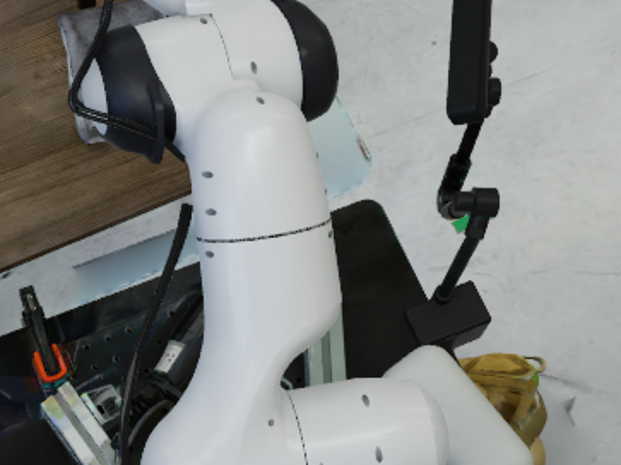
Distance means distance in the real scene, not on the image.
Euclidean distance pixel column 82, row 36 to pixel column 493, row 164 = 1.00 m.
further back: pixel column 301, row 171 or pixel column 505, row 28 = Pixel column 505, row 28.
pixel column 120, row 192 depth (from camera) = 1.83 m.
